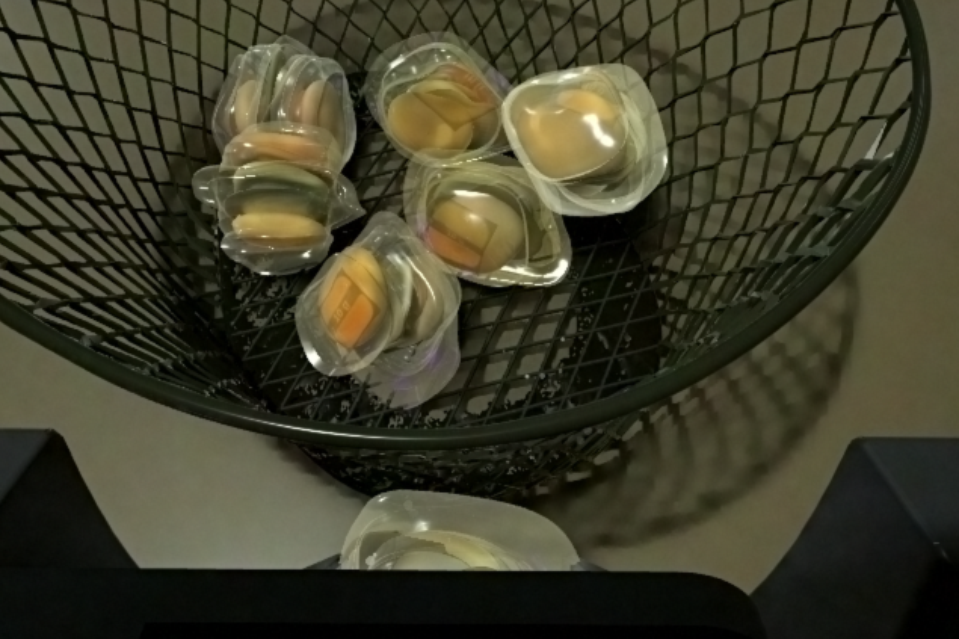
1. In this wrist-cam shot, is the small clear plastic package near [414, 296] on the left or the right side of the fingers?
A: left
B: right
A
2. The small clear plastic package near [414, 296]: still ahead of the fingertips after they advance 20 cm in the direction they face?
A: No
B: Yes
A
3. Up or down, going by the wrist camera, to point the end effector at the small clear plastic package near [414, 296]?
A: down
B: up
B
